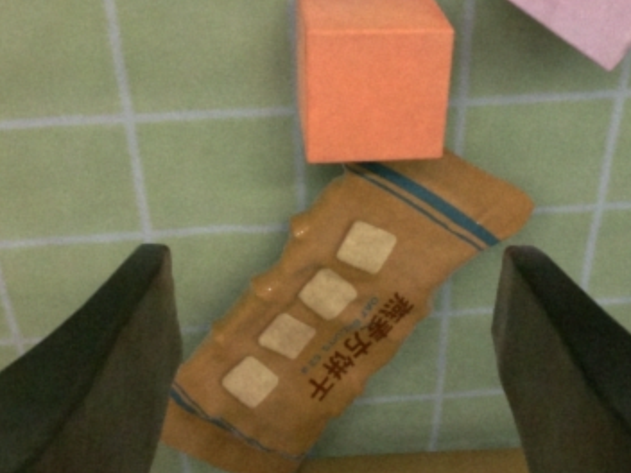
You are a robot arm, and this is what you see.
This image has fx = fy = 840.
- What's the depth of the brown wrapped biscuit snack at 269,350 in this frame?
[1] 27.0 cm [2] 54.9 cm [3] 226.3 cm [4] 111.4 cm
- 1
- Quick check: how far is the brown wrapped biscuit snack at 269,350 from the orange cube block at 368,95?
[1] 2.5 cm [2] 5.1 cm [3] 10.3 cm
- 3
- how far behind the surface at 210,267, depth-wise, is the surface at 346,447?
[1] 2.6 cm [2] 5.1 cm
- 2
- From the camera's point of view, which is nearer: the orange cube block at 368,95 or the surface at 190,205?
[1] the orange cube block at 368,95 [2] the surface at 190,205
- 1
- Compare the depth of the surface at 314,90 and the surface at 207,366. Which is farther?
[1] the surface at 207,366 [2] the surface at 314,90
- 1
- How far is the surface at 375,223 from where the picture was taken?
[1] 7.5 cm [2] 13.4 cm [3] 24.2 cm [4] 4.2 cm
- 3
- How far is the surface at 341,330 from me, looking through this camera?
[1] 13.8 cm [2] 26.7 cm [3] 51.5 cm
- 2
